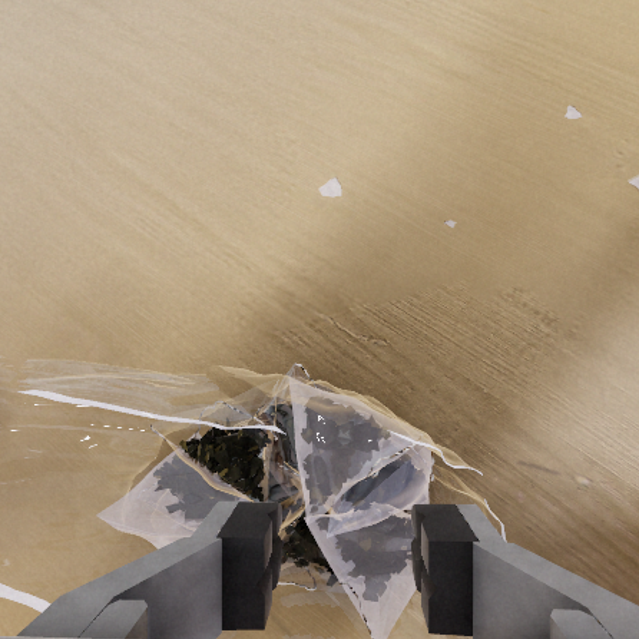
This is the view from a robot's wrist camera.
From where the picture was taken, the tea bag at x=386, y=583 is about 0.12 meters away.
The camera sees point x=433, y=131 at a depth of 0.22 meters.
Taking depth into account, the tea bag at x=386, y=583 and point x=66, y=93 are 0.38 meters apart.
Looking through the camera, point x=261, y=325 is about 0.21 meters away.
